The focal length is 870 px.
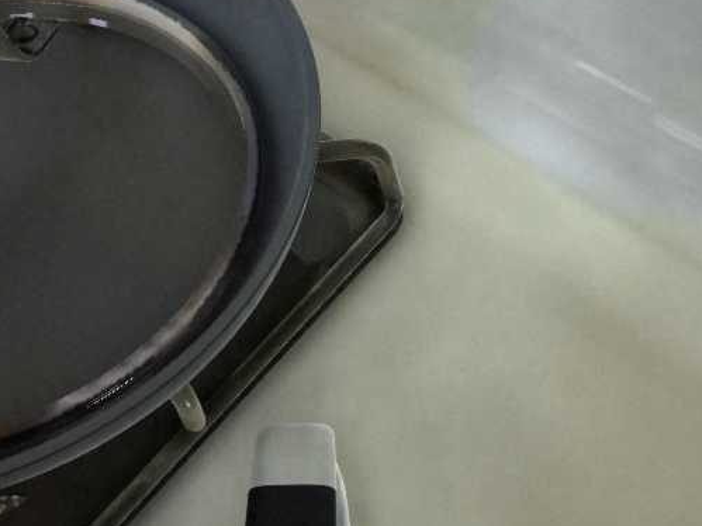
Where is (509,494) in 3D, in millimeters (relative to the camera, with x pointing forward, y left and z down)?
(262, -48, 69)

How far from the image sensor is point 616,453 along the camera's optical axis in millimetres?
269

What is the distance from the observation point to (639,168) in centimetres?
31.2

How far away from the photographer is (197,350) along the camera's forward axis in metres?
0.19

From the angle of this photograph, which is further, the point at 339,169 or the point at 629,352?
the point at 339,169

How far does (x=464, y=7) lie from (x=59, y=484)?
0.22 m

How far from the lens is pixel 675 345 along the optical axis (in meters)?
0.29

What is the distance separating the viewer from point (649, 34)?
0.29 m

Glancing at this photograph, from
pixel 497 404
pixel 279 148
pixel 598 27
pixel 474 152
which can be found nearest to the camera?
pixel 279 148

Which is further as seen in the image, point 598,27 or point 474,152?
point 474,152

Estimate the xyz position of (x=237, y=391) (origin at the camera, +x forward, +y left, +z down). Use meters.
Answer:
(0.268, 0.035, 0.040)

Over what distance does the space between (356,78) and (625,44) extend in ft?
0.34

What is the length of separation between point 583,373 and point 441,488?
6.1 cm

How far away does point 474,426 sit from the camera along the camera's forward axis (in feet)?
0.89

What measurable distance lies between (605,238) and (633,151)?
0.03m

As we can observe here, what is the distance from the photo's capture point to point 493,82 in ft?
1.08

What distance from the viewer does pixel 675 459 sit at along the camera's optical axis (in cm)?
26.8
